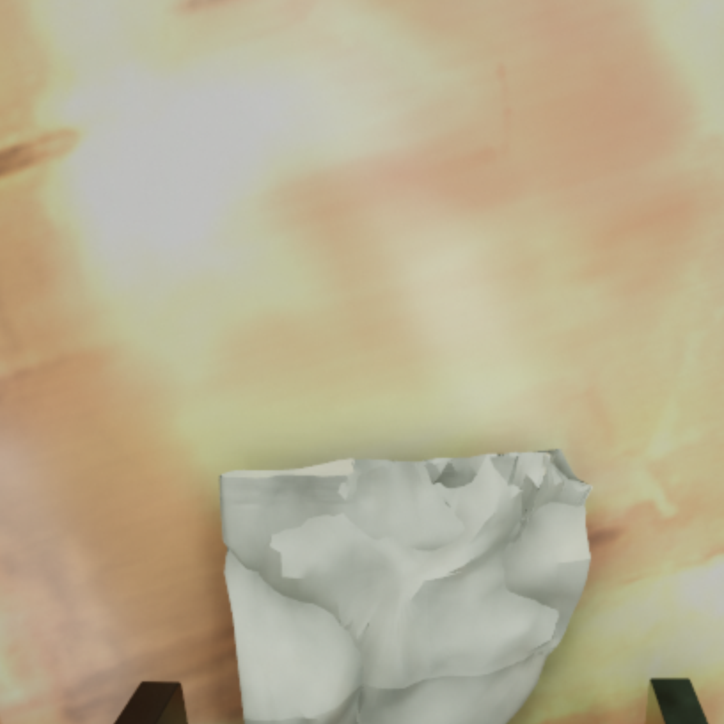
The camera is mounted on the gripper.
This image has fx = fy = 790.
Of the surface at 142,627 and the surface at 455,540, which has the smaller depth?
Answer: The surface at 455,540
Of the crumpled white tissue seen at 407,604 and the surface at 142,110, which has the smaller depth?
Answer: The crumpled white tissue seen at 407,604
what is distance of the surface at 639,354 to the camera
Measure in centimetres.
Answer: About 16.0 centimeters
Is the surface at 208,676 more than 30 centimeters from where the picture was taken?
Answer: Nope
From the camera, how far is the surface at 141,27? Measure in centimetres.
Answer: About 17.6 centimeters
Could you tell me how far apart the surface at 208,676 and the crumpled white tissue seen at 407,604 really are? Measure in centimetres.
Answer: About 5.4 centimeters
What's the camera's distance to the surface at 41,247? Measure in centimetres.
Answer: About 17.7 centimeters
